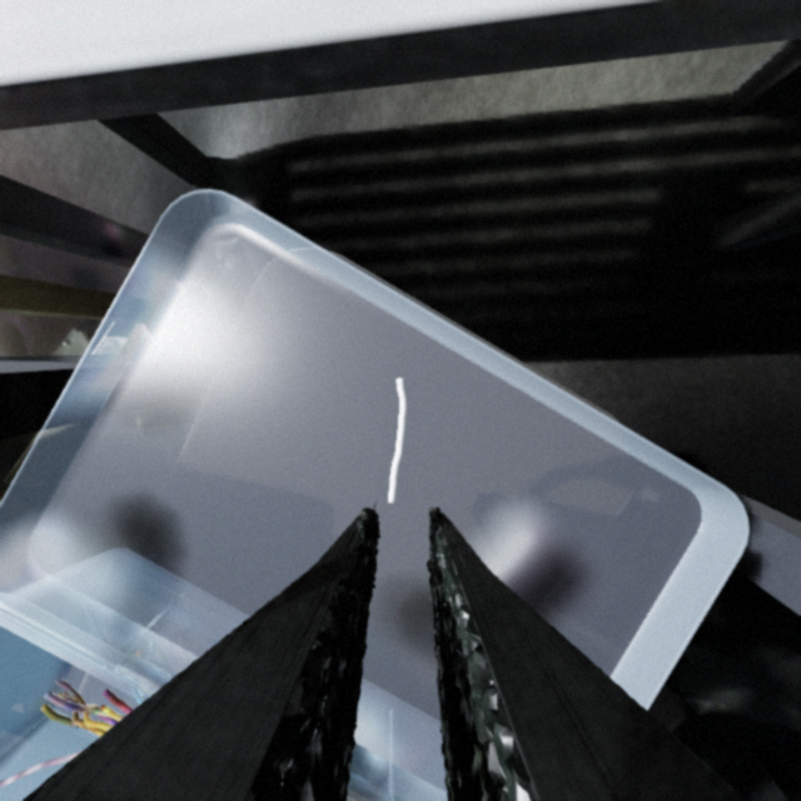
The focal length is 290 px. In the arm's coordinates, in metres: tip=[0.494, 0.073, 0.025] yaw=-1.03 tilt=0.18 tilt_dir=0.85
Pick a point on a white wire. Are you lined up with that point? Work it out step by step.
White wire: at (399, 432)
Going straight down, the gripper lands at: (409, 473)
Offset right in the picture ≈ -0.004 m
Offset up in the picture ≈ 0.020 m
Picture right, in the arm's axes = (cos(yaw), sin(yaw)) = (cos(-1.03), sin(-1.03)) = (0.515, -0.857)
Picture up, in the arm's axes = (-sin(yaw), cos(yaw)) = (0.857, 0.515)
Move = offset right × picture right + offset up × picture up = -0.004 × (0.515, -0.857) + 0.020 × (0.857, 0.515) = (0.015, 0.014) m
Target = tip + move = (0.494, 0.073) + (0.015, 0.014) = (0.509, 0.087) m
Length of the move = √(0.015² + 0.014²) = 0.021 m
Lined up (within 0.02 m)? 0.021 ≥ 0.02, so no
